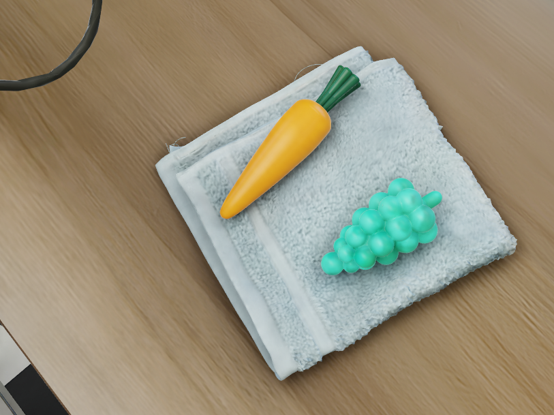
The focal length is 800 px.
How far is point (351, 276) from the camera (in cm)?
50.1
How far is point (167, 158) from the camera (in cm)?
54.4
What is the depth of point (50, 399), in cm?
111.6
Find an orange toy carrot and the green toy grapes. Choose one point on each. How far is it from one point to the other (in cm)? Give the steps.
Orange toy carrot: at (305, 138), depth ≈ 51.4 cm
Green toy grapes: at (388, 223), depth ≈ 48.1 cm
Difference in the image plane ≈ 7.3 cm
Depth difference = 51.4 - 48.1 = 3.3 cm
Straight-line distance = √(difference in the image plane² + depth difference²) = √(7.3² + 3.3²) = 8.0 cm
